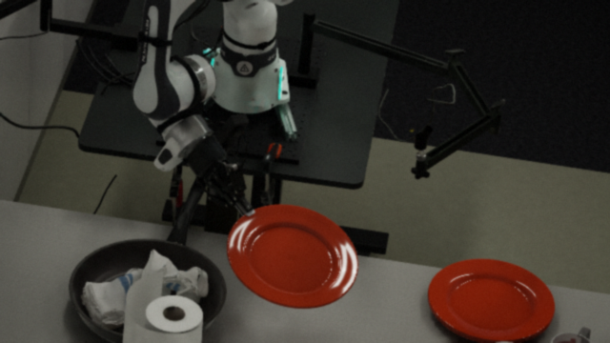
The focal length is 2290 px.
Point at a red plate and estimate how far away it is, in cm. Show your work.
Pixel: (310, 267)
Edges: (228, 256), (357, 256)
Apparent span = 357 − 228 = 129 px
Real span ≈ 25.9 cm
Depth = focal length × real span ÷ apparent span = 2290 × 25.9 ÷ 129 = 459.8 cm
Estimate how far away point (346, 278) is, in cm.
443.6
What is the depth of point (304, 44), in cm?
496.1
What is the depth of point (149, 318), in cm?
415.8
